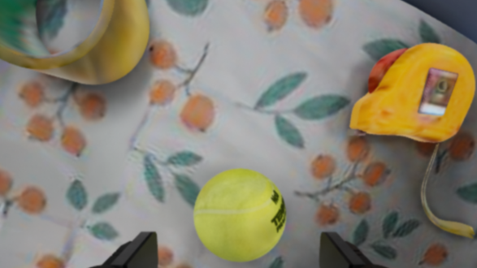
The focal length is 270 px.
Prompt: How much lateral travel brings the tool tip in line with the yellow tape measure seen at (405, 82) in cm? Round it. Write numbers in words.
Response: Right eleven centimetres

Prompt: What direction, left or right, puts the gripper in line with pixel (451, 72)?
Response: Right

Prompt: how much left or right till im lined up with pixel (65, 58)
I need it in cm. Round it. Write numbers in words.
Response: Left ten centimetres

